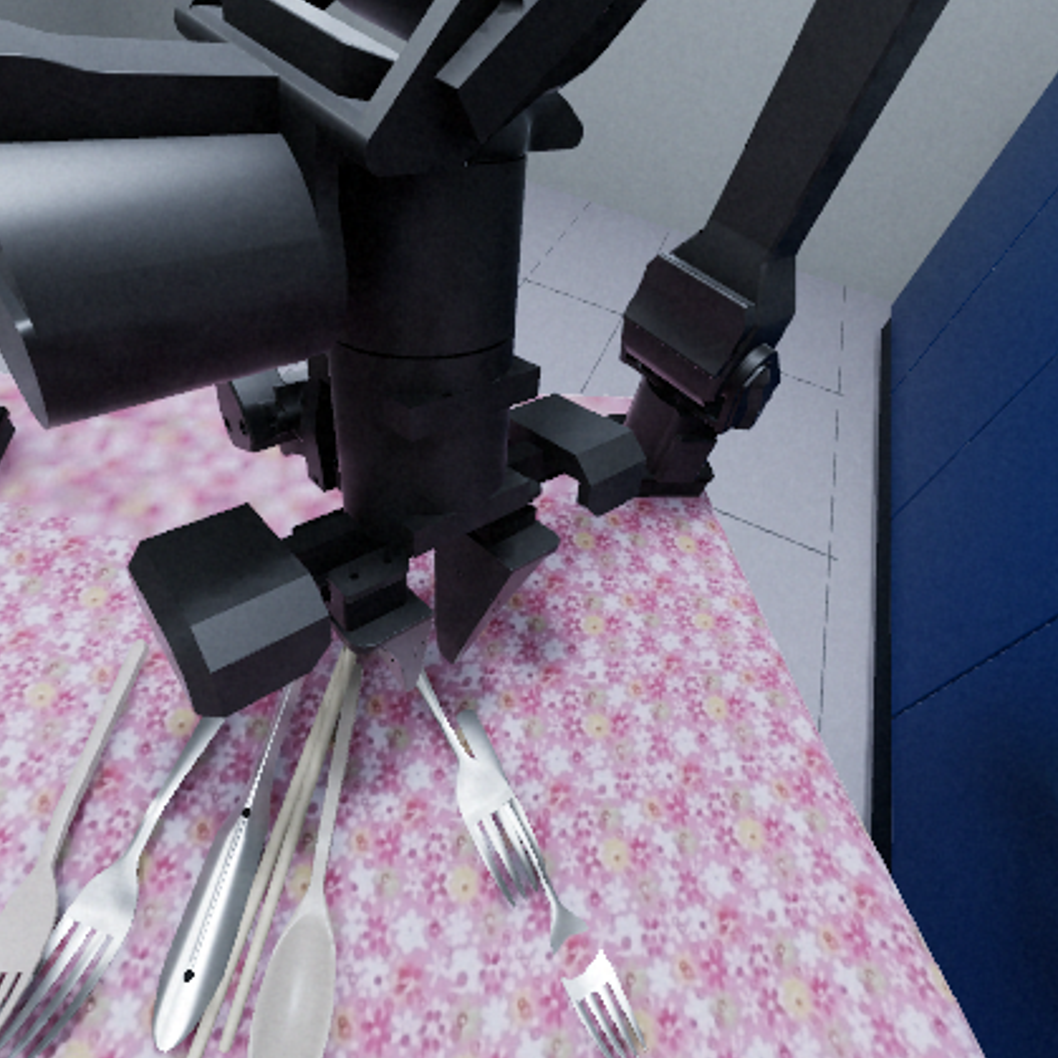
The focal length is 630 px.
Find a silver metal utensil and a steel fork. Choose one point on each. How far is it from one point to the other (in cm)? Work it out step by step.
Silver metal utensil: at (193, 965), depth ≈ 23.7 cm
Steel fork: at (475, 786), depth ≈ 29.8 cm
Difference in the image plane ≈ 11.4 cm
Depth difference = 29.8 − 23.7 = 6.1 cm
Total distance = √(difference in the image plane² + depth difference²) = √(11.4² + 6.1²) = 12.9 cm
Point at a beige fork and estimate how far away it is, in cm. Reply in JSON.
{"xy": [26, 907], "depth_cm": 24.6}
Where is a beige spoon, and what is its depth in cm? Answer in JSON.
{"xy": [296, 1021], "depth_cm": 23.7}
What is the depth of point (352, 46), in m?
0.107
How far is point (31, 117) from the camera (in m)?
0.097
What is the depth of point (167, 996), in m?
0.231
